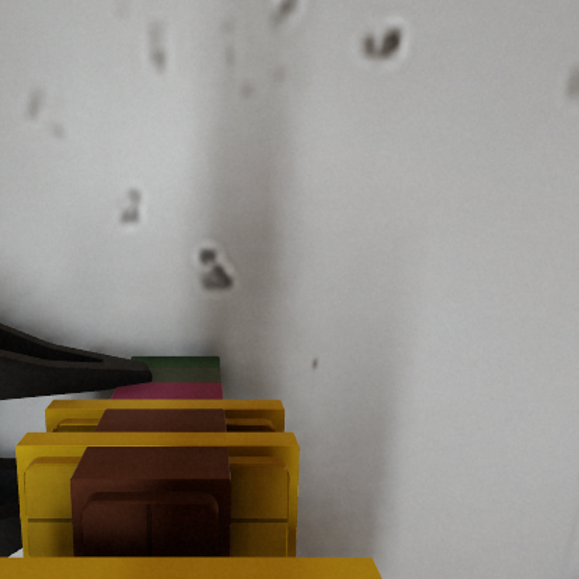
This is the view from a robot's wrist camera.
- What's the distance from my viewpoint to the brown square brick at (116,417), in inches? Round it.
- Somewhere near 6 inches.
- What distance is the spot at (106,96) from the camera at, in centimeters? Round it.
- It's 23 centimeters away.
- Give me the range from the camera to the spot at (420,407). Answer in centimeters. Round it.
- It's roughly 25 centimeters from the lens.
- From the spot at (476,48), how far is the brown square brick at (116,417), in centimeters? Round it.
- roughly 17 centimeters
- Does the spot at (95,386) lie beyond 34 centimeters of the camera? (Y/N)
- N
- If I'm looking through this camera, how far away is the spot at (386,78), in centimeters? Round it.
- The spot at (386,78) sits about 24 centimeters away.
